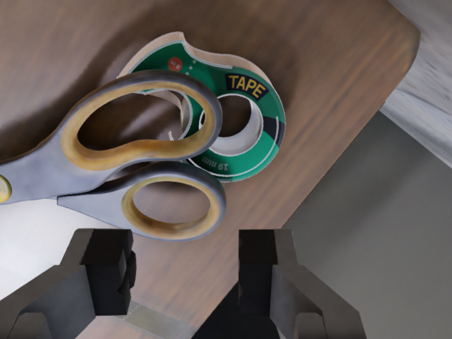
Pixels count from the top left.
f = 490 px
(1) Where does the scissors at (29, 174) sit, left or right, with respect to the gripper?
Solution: Left.
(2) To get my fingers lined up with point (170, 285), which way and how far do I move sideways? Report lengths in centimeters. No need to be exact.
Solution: Left: 2 cm.
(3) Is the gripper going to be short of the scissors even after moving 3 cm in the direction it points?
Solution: Yes.
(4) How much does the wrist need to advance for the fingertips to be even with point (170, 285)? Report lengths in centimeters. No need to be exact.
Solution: Approximately 10 cm.
